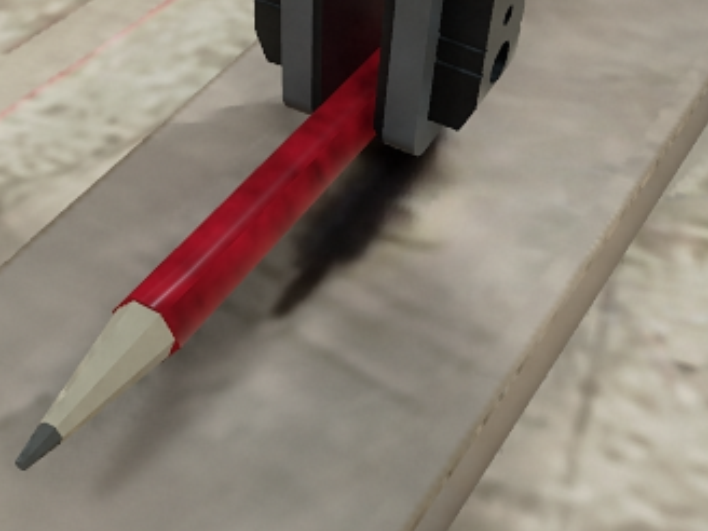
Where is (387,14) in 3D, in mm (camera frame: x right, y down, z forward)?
(4, -33, 161)

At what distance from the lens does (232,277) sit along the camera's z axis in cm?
15.0

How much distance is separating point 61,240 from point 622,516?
0.277 feet

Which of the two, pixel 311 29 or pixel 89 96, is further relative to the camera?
pixel 89 96

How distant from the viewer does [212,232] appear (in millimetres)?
151

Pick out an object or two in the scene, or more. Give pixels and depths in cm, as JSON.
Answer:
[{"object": "red pencil", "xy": [335, 139], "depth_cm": 16.8}]

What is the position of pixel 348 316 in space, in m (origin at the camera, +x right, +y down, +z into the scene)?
(-0.001, 0.007, 0.162)

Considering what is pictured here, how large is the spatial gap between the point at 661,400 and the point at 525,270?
0.097 feet

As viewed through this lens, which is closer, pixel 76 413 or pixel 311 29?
pixel 76 413

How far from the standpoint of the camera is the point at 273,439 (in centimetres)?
14.5

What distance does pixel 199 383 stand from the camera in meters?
0.15

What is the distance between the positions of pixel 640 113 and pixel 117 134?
90mm

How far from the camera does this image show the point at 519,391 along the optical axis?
6.47 inches

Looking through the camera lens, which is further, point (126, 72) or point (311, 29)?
point (126, 72)

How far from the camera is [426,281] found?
0.17m

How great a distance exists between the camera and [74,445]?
14.1cm

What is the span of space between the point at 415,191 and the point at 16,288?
6.0 centimetres

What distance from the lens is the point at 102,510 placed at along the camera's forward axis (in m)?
0.14
